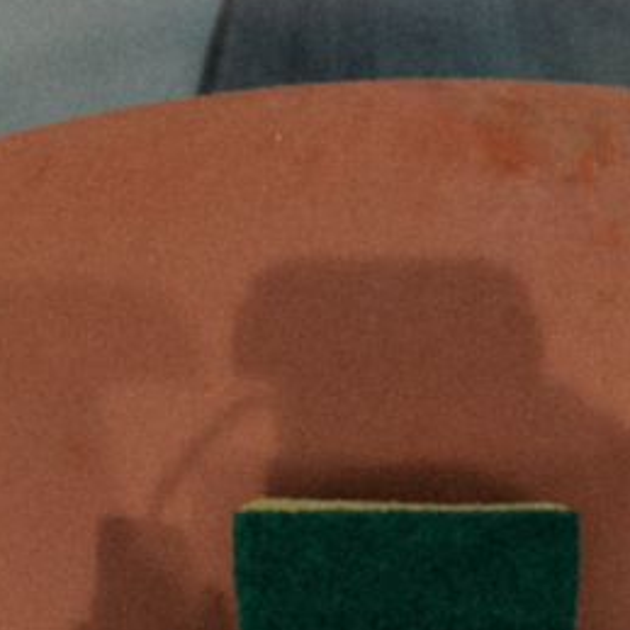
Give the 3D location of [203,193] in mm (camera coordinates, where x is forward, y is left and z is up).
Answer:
(154, 34, 36)

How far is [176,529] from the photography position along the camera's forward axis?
127 mm

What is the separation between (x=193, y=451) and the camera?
0.433 ft

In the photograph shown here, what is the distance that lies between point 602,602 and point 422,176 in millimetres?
126

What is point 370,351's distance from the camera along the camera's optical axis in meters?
0.13

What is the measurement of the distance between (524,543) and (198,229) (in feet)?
0.39

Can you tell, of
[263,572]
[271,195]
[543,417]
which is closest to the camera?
[263,572]

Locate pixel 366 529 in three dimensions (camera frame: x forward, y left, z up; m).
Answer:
(0.092, -0.009, -0.040)

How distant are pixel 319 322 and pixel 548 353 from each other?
0.06m

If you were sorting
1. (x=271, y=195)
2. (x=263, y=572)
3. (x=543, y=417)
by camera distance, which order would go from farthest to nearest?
(x=271, y=195), (x=543, y=417), (x=263, y=572)

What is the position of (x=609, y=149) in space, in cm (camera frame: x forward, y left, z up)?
(13.7, -8.8, 5.2)

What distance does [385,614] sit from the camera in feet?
0.29

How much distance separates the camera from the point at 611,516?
0.358ft

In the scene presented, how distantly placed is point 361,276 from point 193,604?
0.10 m

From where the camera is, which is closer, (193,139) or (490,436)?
(490,436)

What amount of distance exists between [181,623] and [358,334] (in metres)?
0.09

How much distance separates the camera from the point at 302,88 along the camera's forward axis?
159 mm

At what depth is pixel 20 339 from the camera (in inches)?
5.95

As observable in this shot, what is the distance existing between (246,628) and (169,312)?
8.6 centimetres

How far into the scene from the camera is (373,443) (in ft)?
0.41

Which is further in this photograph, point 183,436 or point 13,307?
point 13,307

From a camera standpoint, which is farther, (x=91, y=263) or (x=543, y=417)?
(x=91, y=263)

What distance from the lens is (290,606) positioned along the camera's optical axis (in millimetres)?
91
